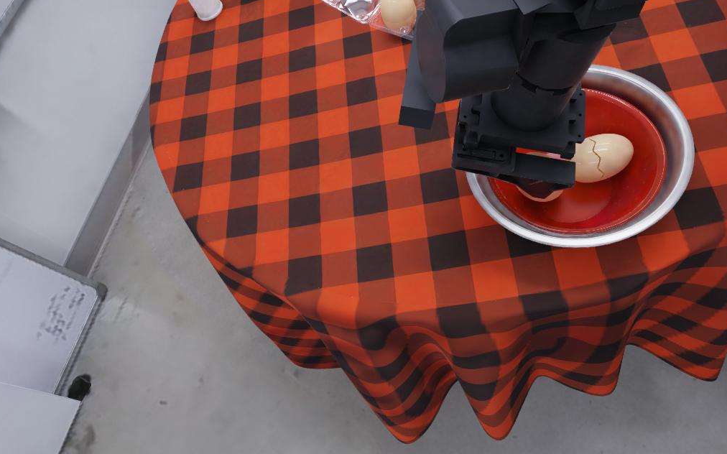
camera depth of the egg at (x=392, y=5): 0.69 m
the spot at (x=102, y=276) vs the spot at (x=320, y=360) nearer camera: the spot at (x=320, y=360)
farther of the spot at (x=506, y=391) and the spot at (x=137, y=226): the spot at (x=137, y=226)
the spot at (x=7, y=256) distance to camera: 1.39 m
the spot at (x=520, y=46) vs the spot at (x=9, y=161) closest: the spot at (x=520, y=46)
